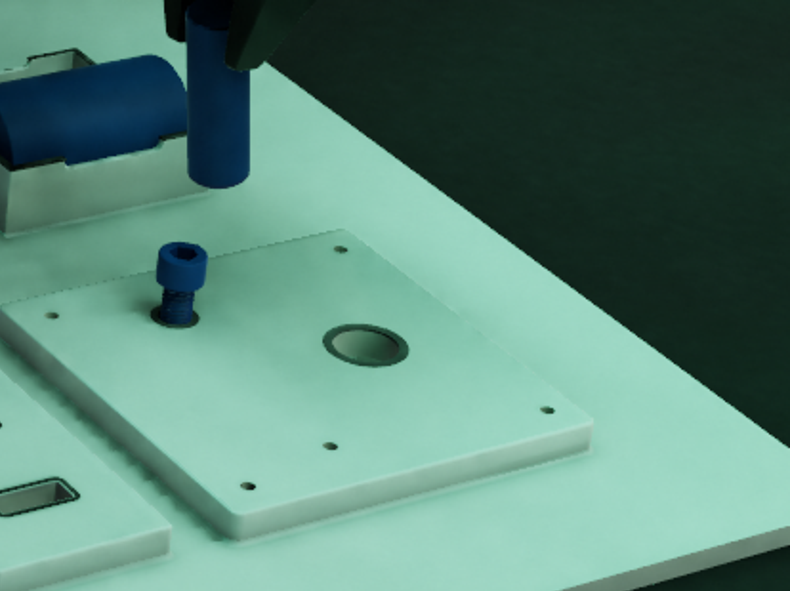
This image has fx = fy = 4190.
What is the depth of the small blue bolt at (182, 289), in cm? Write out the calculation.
Actual span ≈ 2.1 cm
Opposite edges: (182, 242), (182, 323)
Apparent span = 323 − 242 = 81 px
Depth = focal length × actual span / apparent span = 4190 × 2.1 / 81 = 108.6 cm
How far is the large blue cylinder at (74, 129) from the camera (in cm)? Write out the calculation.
Actual span ≈ 2.7 cm
Opposite edges: (63, 70), (81, 163)
Apparent span = √((81 − 63)² + (163 − 70)²) = 95 px
Depth = focal length × actual span / apparent span = 4190 × 2.7 / 95 = 119.1 cm
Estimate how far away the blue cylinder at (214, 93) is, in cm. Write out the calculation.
Actual span ≈ 1.6 cm
Opposite edges: (187, 94), (249, 93)
Apparent span = √((249 − 187)² + (94 − 93)²) = 62 px
Depth = focal length × actual span / apparent span = 4190 × 1.6 / 62 = 108.1 cm
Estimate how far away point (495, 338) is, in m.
1.095
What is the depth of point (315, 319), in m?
1.077
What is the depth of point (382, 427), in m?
1.033
